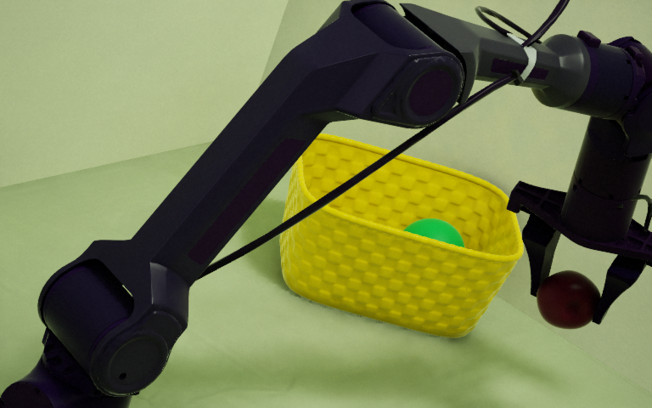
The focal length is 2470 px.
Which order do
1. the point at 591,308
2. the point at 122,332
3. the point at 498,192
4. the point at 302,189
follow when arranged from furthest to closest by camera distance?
the point at 498,192 > the point at 302,189 > the point at 591,308 > the point at 122,332

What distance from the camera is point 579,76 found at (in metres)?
1.874

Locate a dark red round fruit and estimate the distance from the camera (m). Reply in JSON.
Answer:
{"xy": [581, 297], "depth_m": 2.065}

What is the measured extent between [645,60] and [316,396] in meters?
0.418

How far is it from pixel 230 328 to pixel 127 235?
0.530ft

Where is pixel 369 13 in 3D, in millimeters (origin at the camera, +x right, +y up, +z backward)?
(32, 139, -1798)

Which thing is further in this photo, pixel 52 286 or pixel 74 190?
pixel 74 190

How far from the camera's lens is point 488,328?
7.697 feet

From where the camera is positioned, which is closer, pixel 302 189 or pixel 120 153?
pixel 302 189

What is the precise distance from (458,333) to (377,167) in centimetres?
52.9

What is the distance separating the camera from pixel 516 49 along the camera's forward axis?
6.028 ft

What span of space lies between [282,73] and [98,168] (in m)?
0.661

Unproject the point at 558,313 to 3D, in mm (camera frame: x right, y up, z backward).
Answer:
(194, -91, -2067)

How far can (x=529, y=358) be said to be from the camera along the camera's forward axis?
231.7cm

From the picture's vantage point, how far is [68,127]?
2.310 m

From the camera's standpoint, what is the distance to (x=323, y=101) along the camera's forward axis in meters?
1.746

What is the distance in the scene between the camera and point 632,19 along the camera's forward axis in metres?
2.284

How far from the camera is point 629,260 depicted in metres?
2.033
